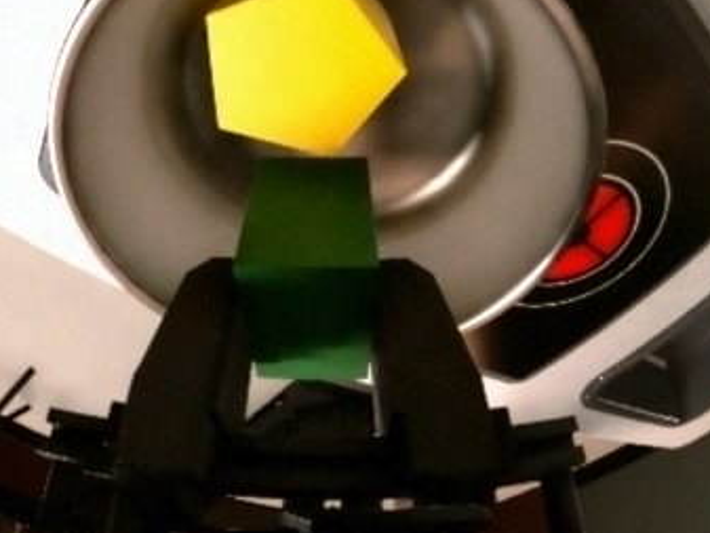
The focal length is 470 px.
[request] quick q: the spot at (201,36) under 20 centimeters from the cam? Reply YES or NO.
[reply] YES.
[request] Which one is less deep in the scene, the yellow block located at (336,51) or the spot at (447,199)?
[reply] The yellow block located at (336,51).
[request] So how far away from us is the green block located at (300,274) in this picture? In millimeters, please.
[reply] Approx. 84 millimeters.
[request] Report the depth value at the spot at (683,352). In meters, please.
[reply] Approx. 0.404 meters.
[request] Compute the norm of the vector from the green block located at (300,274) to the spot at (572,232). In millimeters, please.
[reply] Approx. 64 millimeters.
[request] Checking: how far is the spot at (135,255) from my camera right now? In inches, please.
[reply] Approx. 4.5 inches.
